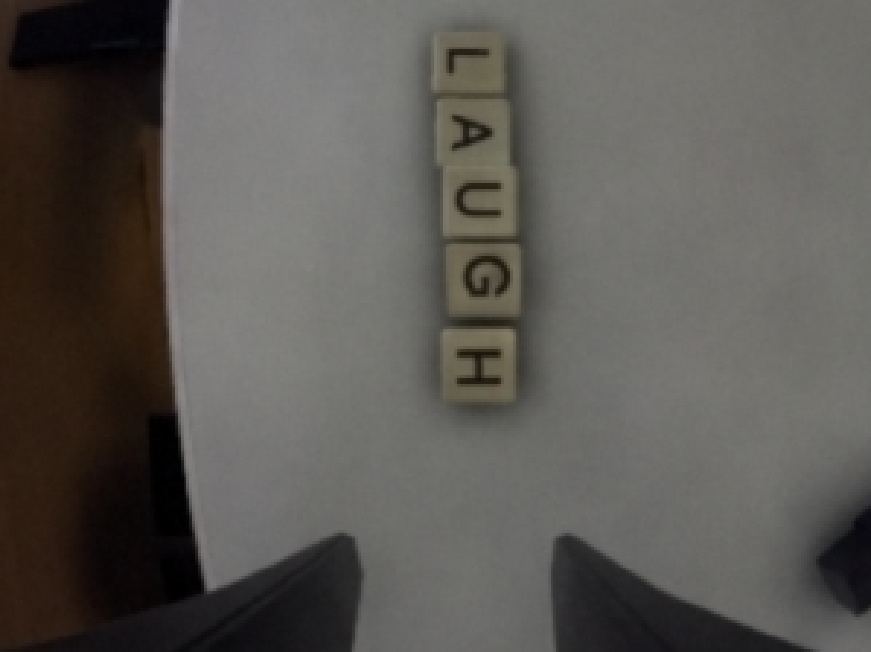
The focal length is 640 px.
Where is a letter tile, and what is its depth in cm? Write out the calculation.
Location: (464, 141)
Edge pixels: (437, 133), (509, 133)
Apparent size = 509 − 437 = 72 px
Physical size ≈ 1.8 cm
Distance from the camera = focal length × physical size / apparent size = 640 × 1.8 / 72 = 16.0 cm
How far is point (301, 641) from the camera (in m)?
0.069
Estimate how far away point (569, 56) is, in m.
0.159
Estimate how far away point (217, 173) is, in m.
0.158
